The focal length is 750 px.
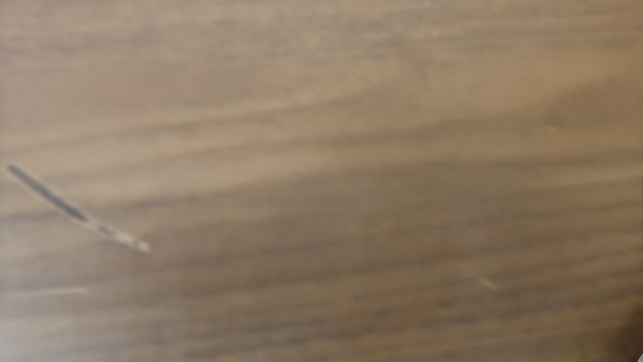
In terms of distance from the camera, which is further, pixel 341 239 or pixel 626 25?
pixel 626 25

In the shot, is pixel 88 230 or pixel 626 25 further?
pixel 626 25

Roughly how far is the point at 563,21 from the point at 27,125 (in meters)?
0.147

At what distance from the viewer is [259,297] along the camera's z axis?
0.188 m

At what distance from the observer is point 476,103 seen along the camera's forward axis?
0.206 meters

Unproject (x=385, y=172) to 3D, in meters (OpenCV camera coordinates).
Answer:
(0.017, -0.002, 0.198)

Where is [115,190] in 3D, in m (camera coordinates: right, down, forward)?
(-0.050, 0.002, 0.183)

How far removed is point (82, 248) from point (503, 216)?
11.0cm

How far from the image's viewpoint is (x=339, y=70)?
0.198 meters

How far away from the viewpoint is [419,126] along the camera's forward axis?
0.661ft

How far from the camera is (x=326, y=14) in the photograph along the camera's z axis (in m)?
0.199

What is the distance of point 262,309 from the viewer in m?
0.188

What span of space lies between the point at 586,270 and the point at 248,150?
99mm

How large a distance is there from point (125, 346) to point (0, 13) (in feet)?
0.280

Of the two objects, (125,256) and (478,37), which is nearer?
(125,256)

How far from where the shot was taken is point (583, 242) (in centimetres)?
20.9

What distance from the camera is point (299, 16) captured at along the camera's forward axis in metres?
0.197

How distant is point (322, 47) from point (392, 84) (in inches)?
0.84

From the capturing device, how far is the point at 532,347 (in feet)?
0.664

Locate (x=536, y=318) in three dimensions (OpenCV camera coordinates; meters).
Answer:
(0.058, 0.037, 0.203)
